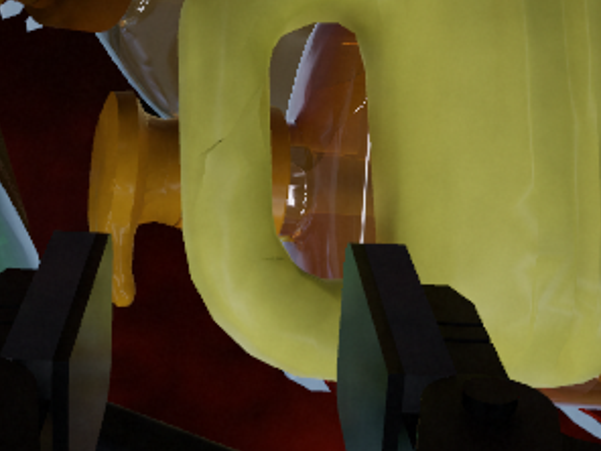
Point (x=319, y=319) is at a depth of 23.2 cm.
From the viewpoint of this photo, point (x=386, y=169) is 24.8 cm away.
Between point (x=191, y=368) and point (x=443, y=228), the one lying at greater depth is point (x=191, y=368).
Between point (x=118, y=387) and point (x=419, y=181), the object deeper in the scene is point (x=118, y=387).
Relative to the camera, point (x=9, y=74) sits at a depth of 48.1 cm.
